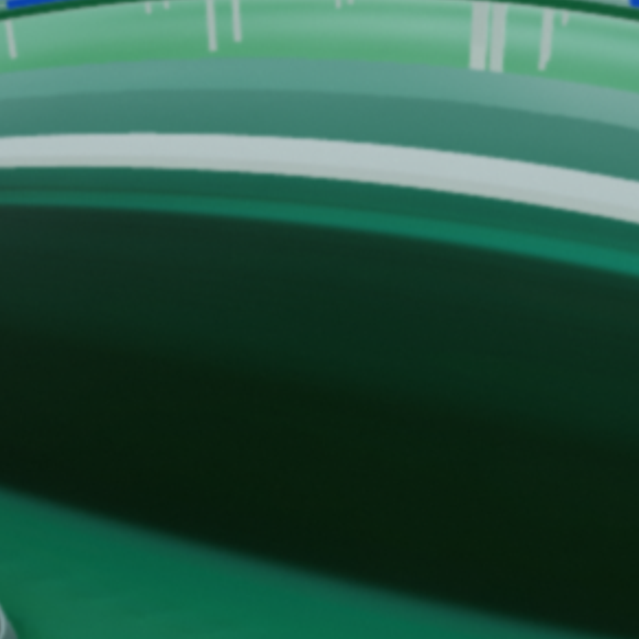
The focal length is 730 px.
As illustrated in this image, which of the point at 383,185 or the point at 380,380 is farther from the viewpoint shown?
the point at 383,185

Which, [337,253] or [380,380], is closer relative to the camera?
[380,380]

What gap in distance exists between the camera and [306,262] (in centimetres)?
32.9

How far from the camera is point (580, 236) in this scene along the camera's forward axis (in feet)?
1.158

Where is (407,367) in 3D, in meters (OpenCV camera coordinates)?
(0.031, 0.017, 0.255)

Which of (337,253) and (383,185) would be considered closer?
(337,253)

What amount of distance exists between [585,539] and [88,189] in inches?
14.26

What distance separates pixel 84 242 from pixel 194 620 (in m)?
0.248

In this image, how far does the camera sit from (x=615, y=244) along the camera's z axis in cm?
34.5

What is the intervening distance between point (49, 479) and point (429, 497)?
11.6 cm

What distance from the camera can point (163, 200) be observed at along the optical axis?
408 millimetres

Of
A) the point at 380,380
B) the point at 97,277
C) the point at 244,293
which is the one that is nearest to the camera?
the point at 380,380

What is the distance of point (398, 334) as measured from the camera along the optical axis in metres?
0.274

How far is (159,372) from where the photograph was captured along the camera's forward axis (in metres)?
0.259

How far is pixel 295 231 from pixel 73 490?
189 millimetres

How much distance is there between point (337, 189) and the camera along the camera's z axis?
0.408 metres

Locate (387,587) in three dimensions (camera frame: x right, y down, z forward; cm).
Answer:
(1.7, 6.6, 17.2)

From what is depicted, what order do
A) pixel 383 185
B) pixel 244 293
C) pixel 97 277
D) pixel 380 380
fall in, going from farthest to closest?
pixel 383 185 → pixel 97 277 → pixel 244 293 → pixel 380 380

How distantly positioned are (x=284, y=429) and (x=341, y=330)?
61mm

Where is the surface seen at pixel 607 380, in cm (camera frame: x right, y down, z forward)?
(10.2, 1.9, 24.5)

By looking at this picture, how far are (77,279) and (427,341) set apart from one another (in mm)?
165

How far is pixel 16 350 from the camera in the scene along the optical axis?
279 mm

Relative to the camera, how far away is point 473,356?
0.260 meters
